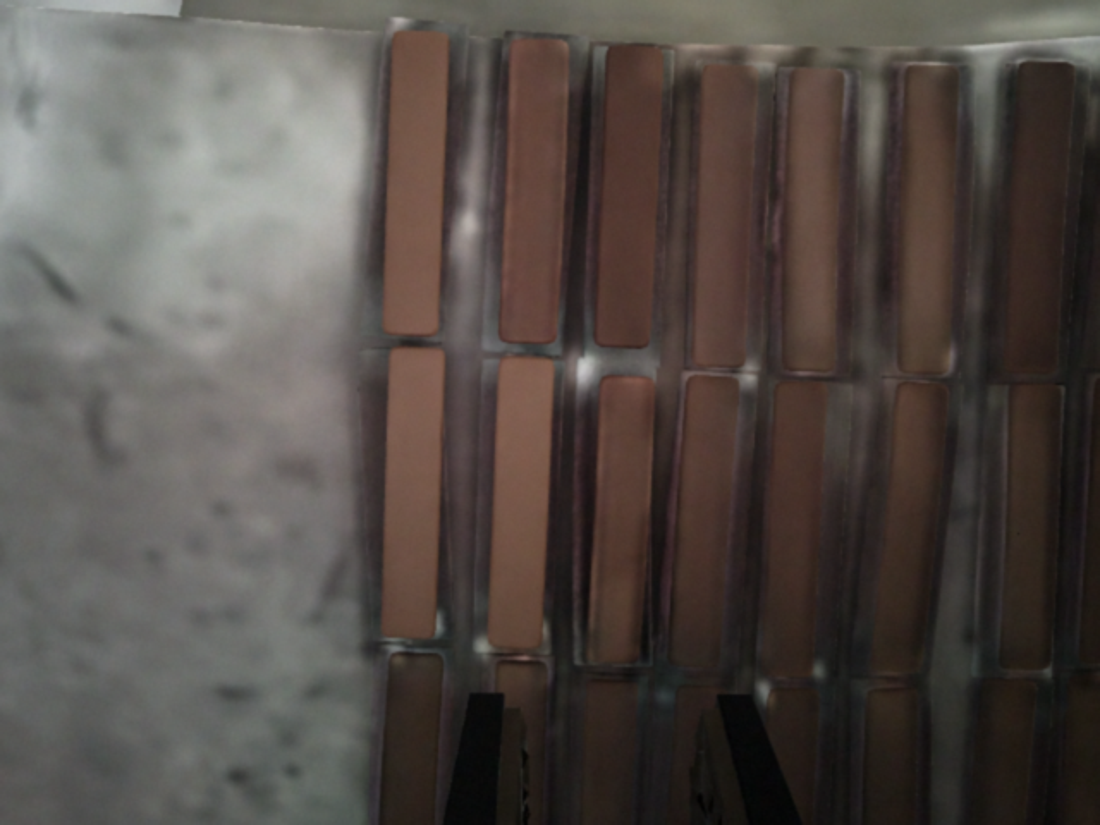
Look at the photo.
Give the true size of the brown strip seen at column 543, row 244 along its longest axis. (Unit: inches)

around 2.6 in

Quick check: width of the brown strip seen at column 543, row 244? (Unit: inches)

around 0.5 in

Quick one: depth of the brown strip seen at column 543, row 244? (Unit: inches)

around 7.4 in

